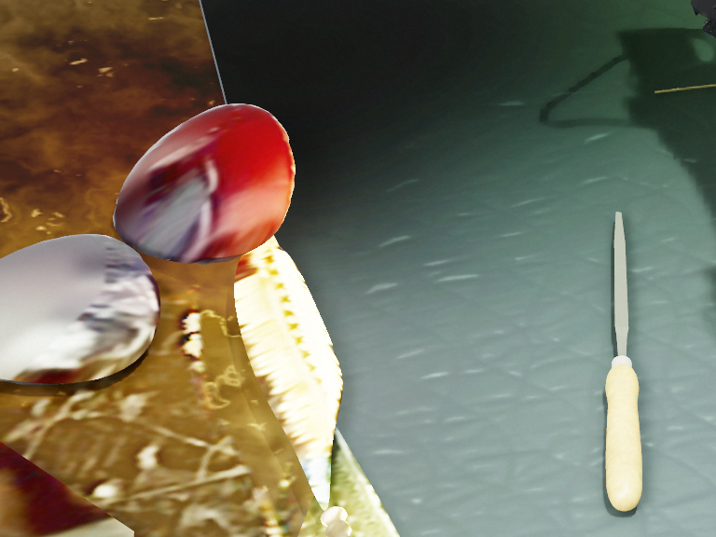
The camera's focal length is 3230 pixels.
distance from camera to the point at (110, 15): 272 cm.
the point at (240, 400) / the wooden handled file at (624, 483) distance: 29 cm.
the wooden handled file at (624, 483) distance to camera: 227 cm.
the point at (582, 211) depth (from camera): 255 cm.
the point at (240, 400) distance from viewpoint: 235 cm.
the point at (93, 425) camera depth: 232 cm.
